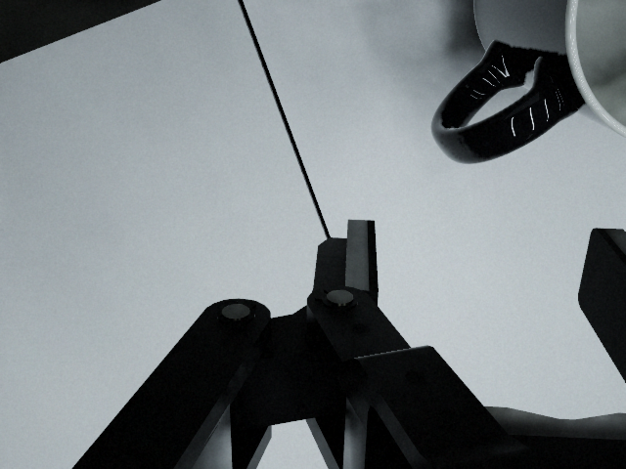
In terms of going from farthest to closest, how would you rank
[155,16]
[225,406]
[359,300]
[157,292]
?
[157,292], [155,16], [359,300], [225,406]

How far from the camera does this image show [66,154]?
28.7 cm

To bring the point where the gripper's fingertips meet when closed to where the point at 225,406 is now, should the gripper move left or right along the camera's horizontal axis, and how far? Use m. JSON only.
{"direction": "left", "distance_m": 0.054}

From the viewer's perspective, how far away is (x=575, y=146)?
29.8cm

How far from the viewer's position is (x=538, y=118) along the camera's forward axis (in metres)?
0.205

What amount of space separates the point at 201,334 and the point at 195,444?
25 millimetres

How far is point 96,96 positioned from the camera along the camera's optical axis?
0.914ft

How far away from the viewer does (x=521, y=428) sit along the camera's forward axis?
0.095m

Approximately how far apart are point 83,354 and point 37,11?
76.9 cm

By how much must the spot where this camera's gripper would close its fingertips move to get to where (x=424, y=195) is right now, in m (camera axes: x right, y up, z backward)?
(0.010, 0.023, -0.134)

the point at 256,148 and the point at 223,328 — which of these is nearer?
the point at 223,328

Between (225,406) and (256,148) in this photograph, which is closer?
(225,406)

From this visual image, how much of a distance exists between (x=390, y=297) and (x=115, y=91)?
0.154m

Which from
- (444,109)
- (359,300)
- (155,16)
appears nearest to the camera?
(359,300)

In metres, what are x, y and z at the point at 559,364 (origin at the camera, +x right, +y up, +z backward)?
(0.125, -0.066, -0.341)

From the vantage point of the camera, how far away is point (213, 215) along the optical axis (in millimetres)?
301

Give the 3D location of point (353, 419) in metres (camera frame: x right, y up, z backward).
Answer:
(0.006, -0.028, -0.103)

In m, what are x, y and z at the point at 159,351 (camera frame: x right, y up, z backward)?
(-0.074, -0.056, -0.325)

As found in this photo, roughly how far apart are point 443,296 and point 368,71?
113 mm

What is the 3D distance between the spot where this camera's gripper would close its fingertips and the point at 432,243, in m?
0.144

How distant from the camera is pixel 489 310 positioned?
0.327 meters

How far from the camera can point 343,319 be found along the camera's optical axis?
11.7 centimetres

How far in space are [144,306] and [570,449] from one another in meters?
0.252

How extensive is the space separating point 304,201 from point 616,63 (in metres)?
0.142

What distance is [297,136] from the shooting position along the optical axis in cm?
29.0

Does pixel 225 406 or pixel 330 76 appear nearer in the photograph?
pixel 225 406

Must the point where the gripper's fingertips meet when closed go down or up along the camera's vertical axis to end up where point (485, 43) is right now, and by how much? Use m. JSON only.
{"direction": "up", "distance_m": 0.082}
